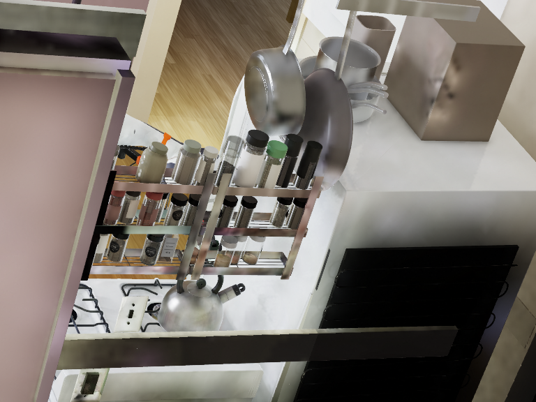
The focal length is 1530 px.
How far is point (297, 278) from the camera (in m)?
4.39
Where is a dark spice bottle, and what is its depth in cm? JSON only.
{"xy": [311, 147], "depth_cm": 396.2}
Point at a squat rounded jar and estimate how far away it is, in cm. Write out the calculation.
Pixel: (146, 169)
Opposite edges: (147, 182), (159, 142)
Span in the image = √((159 - 147)² + (182 - 142)²) = 42 px
True span ≈ 10.4 cm
Depth = focal length · true span / span in the image = 1530 · 10.4 / 42 = 378.9 cm
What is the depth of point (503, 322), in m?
4.70
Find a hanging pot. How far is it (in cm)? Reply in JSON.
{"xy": [272, 66], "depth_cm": 399.4}
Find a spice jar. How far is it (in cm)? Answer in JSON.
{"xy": [226, 245], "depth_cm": 400.7}
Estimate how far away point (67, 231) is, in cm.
357.7
